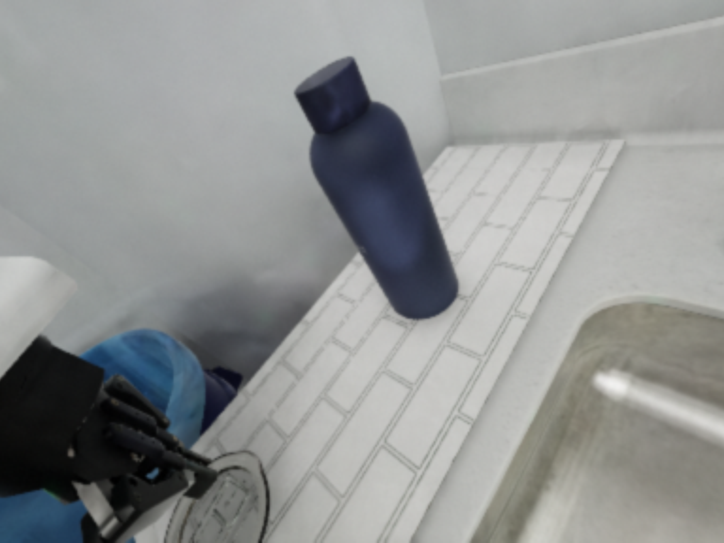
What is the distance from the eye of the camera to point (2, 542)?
0.554 meters

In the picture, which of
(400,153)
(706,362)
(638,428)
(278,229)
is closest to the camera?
(400,153)

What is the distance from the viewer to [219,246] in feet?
2.194

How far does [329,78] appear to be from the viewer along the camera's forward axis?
18.5cm

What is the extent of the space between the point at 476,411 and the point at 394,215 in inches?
6.16

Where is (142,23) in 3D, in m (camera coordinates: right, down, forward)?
(-0.287, -0.322, 0.406)

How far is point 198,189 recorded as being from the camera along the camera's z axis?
575 mm

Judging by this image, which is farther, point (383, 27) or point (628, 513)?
point (383, 27)

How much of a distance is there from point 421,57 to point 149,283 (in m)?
0.733

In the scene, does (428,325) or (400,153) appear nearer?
(400,153)

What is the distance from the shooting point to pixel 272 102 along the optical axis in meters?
0.478

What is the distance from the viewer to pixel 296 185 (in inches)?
22.66

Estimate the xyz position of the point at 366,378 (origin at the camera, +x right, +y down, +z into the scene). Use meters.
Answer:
(0.003, 0.099, 0.300)

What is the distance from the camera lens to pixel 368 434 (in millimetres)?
264

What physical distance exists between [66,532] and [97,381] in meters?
0.806

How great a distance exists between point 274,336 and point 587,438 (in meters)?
0.741

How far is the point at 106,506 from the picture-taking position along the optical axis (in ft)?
0.522
